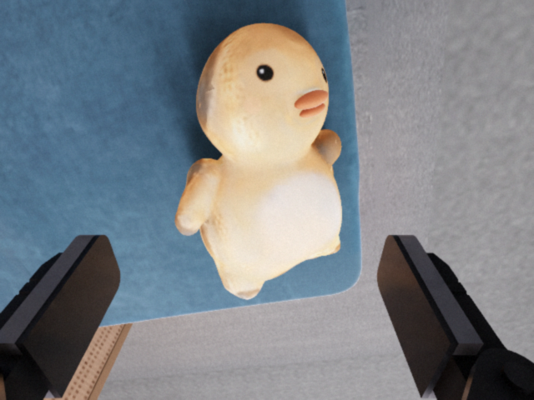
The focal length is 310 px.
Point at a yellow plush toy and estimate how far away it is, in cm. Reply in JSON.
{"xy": [268, 135], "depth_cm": 19.0}
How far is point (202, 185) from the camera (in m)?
0.227
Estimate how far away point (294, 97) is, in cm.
18.3
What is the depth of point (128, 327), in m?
1.266
